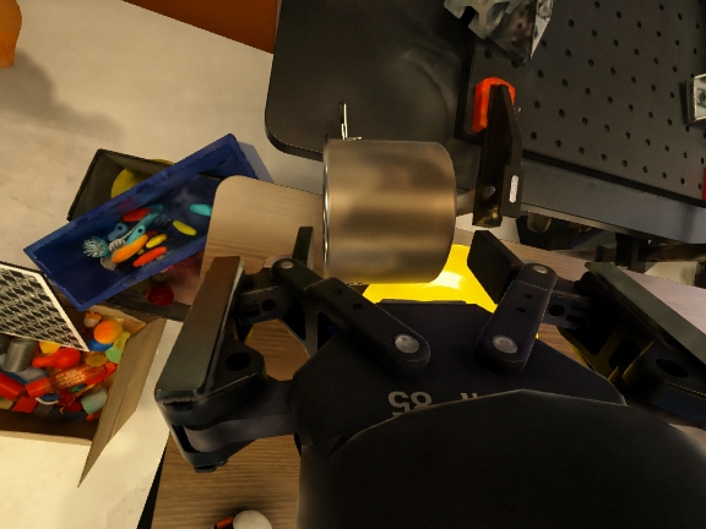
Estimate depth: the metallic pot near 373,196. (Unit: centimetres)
~15.0 centimeters
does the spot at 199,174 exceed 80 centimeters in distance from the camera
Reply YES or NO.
NO
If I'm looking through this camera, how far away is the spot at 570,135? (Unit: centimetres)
~25.5 centimeters
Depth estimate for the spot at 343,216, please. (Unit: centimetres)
~14.9 centimeters
